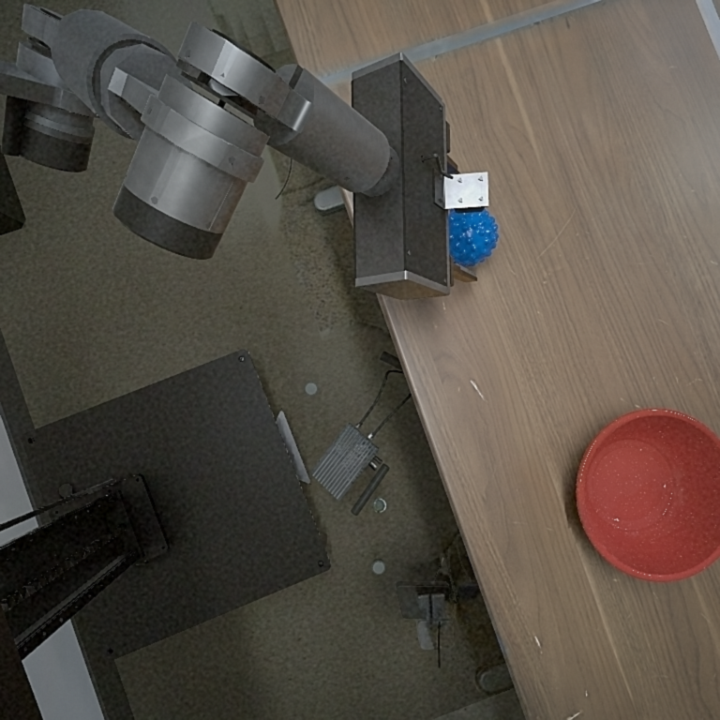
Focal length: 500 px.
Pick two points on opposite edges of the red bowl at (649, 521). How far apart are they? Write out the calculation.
True size ≈ 16.4 cm
Opposite edges: (647, 408), (647, 581)
Size in pixels = 581 − 408 = 173 px
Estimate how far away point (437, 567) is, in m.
1.39
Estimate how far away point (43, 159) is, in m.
0.42
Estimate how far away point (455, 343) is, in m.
0.54
